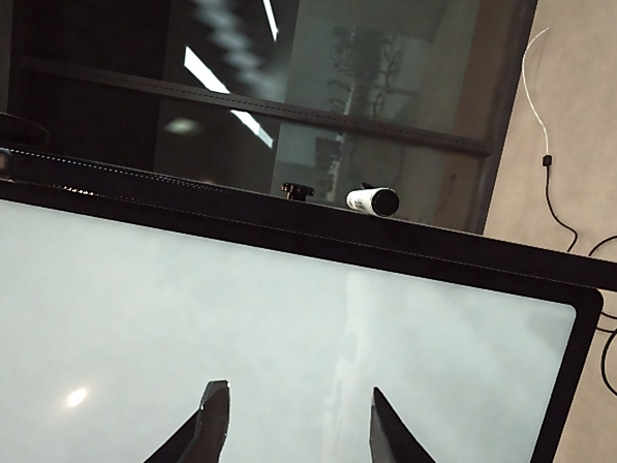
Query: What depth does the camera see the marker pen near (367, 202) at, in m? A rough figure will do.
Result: 0.19 metres
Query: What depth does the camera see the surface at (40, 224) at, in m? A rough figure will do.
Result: 0.25 metres
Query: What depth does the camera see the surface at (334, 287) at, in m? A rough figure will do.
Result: 0.24 metres
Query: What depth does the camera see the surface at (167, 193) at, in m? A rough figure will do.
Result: 0.22 metres
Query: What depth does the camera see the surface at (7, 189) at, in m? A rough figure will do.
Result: 0.24 metres
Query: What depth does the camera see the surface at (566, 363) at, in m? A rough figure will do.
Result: 0.24 metres
